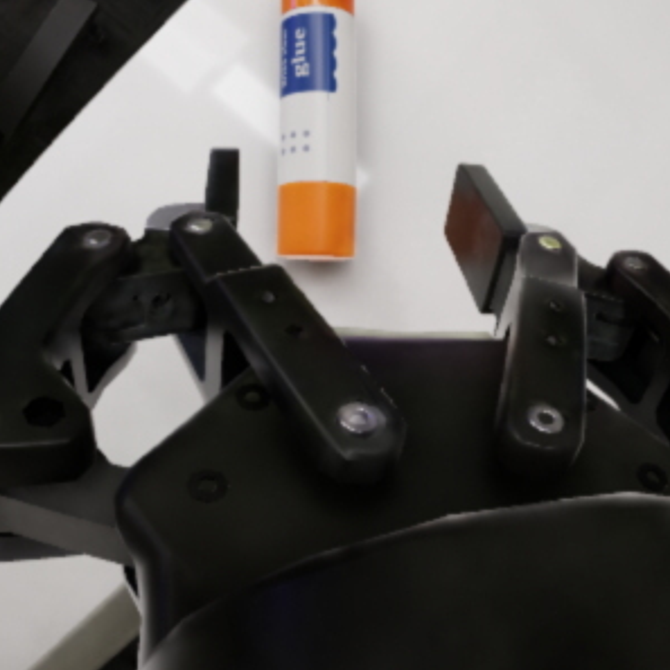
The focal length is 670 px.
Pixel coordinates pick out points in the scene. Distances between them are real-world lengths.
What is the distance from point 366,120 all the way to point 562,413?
180 mm

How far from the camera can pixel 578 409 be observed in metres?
0.088

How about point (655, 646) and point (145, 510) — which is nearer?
point (655, 646)

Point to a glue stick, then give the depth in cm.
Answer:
[316,138], 21.3 cm

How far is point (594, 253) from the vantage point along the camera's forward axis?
0.258 meters

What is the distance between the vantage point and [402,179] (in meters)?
0.245

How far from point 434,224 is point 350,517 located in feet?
0.606

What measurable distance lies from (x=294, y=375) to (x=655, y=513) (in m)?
0.049

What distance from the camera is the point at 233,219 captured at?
0.130 m

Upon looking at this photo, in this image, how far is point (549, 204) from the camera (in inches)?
10.01

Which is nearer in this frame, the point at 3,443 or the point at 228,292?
the point at 3,443

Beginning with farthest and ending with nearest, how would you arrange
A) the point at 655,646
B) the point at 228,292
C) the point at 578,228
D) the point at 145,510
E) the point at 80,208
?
1. the point at 578,228
2. the point at 80,208
3. the point at 228,292
4. the point at 145,510
5. the point at 655,646

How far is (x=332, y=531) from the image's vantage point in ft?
0.248

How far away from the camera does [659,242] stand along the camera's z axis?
26.3cm

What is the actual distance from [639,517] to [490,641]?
0.016m

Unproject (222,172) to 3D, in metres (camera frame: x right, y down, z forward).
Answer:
(-0.025, -0.036, 0.145)

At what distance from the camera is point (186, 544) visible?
0.071 metres

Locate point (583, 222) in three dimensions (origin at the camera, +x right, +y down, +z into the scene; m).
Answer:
(0.101, -0.042, 0.257)
